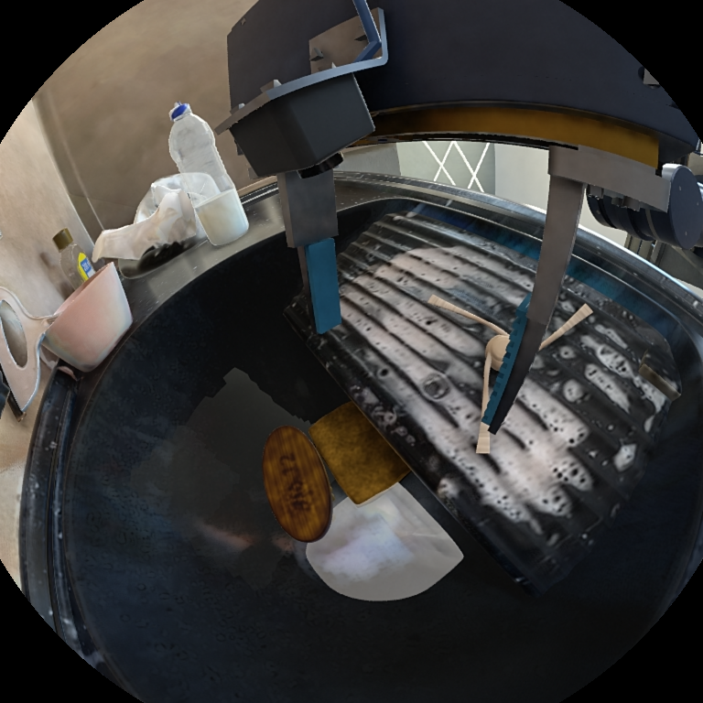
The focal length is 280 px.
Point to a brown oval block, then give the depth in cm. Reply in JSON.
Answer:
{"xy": [286, 466], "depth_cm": 26.6}

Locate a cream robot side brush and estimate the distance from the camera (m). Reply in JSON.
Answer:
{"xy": [483, 442], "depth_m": 0.160}

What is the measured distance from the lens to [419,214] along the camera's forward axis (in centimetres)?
31.1

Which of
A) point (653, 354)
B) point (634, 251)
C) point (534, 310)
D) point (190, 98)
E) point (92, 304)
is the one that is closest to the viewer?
point (534, 310)

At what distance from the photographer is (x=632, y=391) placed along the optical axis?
124mm

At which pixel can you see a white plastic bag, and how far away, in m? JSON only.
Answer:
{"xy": [150, 246], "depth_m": 0.314}

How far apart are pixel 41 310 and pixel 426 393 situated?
444 mm

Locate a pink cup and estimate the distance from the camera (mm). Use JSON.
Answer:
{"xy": [103, 326], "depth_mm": 209}

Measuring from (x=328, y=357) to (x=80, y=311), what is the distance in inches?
10.24

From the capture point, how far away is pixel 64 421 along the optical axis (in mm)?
158

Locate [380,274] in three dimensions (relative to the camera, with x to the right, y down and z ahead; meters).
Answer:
(0.032, -0.084, 0.299)

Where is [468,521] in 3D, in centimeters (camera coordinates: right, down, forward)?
(7.7, 11.2, 15.2)

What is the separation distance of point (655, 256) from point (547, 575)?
2.380 ft

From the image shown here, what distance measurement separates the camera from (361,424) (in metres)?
0.298

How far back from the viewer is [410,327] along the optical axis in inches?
9.75

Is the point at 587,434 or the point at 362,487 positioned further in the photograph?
the point at 362,487

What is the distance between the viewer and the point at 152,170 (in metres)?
0.389

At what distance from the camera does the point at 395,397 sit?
22.3 cm

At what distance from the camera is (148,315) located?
25.8 cm

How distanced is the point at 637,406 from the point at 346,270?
12.74 inches

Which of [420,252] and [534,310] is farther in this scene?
[420,252]
